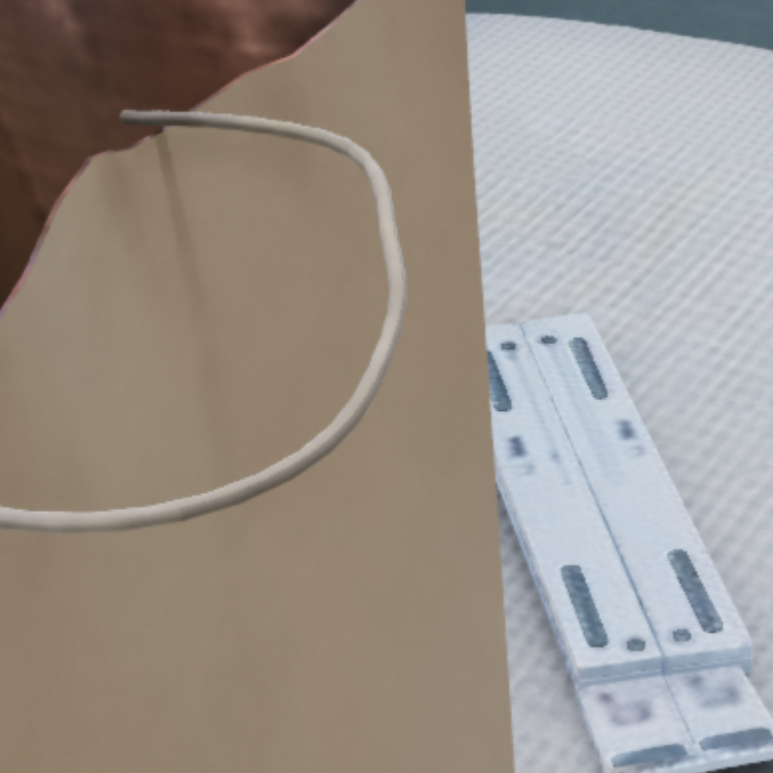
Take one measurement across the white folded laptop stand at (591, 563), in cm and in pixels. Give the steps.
Actual size ≈ 6.4 cm
Opposite edges: (537, 589), (690, 517)
Apparent size = √((690 − 537)² + (589 − 517)²) = 169 px
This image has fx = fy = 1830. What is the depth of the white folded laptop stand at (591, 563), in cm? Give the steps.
Distance = focal length × actual size / apparent size = 1830 × 6.4 / 169 = 69.3 cm
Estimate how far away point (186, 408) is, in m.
0.346
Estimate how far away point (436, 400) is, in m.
0.435
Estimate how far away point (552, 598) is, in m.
0.635
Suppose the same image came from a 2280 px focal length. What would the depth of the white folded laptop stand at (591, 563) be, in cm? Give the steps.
Distance = focal length × actual size / apparent size = 2280 × 6.4 / 169 = 86.3 cm
